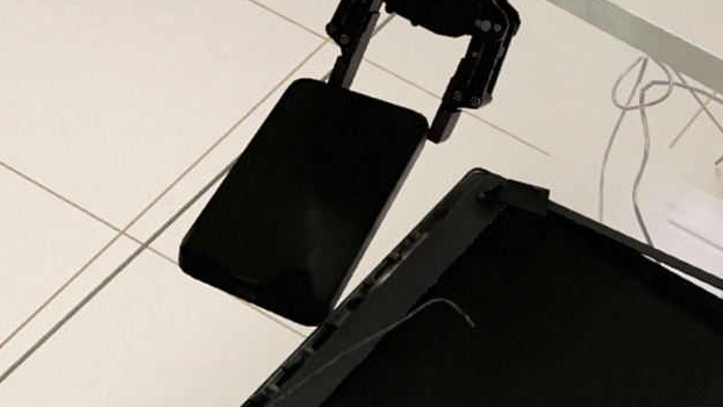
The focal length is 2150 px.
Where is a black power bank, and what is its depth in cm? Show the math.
Position in the image: (253, 238)
Edge pixels: (238, 157), (375, 233)
Size in pixels = √((375 − 238)² + (233 − 157)²) = 157 px
Real size ≈ 8.3 cm
Distance = focal length × real size ÷ size in pixels = 2150 × 8.3 ÷ 157 = 113.7 cm
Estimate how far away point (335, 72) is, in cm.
115.8
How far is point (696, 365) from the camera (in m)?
1.063
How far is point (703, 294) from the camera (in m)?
1.097
